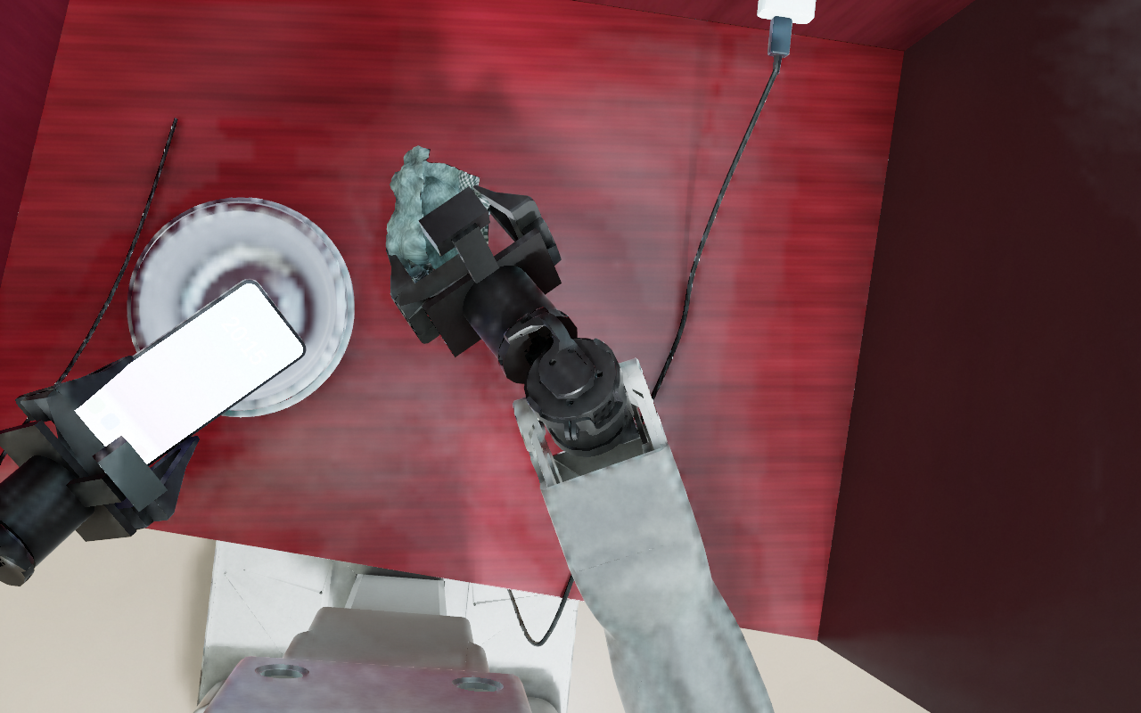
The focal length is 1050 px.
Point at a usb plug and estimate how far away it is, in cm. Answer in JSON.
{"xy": [777, 47], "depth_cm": 83.0}
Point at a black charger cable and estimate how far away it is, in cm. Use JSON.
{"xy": [751, 129], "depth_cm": 85.6}
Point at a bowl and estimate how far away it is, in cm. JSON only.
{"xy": [281, 405], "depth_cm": 89.7}
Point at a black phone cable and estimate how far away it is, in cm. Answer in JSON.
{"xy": [135, 239], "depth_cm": 90.2}
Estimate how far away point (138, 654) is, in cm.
164.1
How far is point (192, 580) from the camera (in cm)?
165.6
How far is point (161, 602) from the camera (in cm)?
164.8
